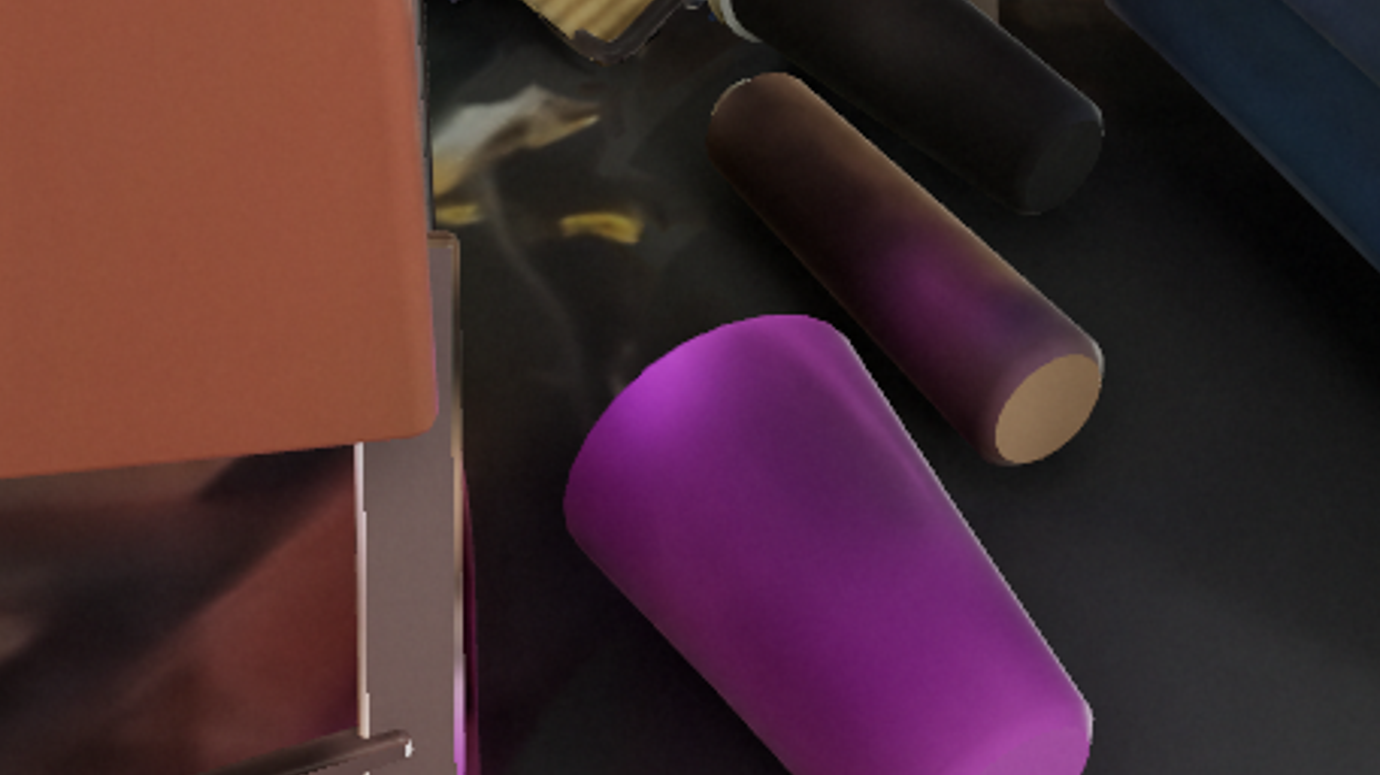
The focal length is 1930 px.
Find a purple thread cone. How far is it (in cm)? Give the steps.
Pixel: (794, 594)
Edges: (729, 702), (950, 497)
Size in pixels = √((950 − 729)² + (702 − 497)²) = 301 px
Actual size ≈ 4.7 cm
Distance = focal length × actual size / size in pixels = 1930 × 4.7 / 301 = 30.1 cm
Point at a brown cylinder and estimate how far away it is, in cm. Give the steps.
Pixel: (851, 198)
Edges: (847, 314), (949, 212)
Size in pixels = √((949 − 847)² + (314 − 212)²) = 144 px
Actual size ≈ 2.9 cm
Distance = focal length × actual size / size in pixels = 1930 × 2.9 / 144 = 38.9 cm
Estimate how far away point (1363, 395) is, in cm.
40.9
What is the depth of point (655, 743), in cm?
31.9
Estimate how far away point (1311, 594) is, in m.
0.360
